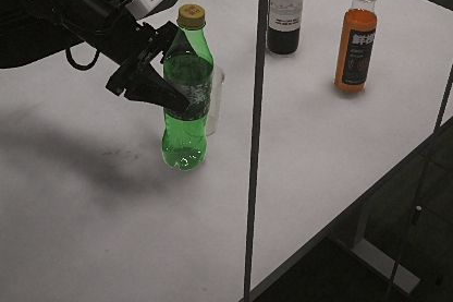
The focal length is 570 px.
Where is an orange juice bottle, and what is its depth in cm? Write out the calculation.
Location: (355, 76)
Edge pixels: (341, 34), (373, 39)
Span in pixels = √((373 - 341)² + (39 - 34)²) = 32 px
Real span ≈ 5.2 cm
Depth = focal length × real span / span in pixels = 570 × 5.2 / 32 = 92.6 cm
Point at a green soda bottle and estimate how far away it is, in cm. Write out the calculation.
Location: (190, 68)
Edge pixels: (172, 86), (212, 87)
Span in pixels = √((212 - 172)² + (87 - 86)²) = 40 px
Real span ≈ 5.1 cm
Depth = focal length × real span / span in pixels = 570 × 5.1 / 40 = 72.7 cm
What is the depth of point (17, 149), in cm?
80.4
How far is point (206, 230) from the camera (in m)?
0.713
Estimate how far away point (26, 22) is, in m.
1.127
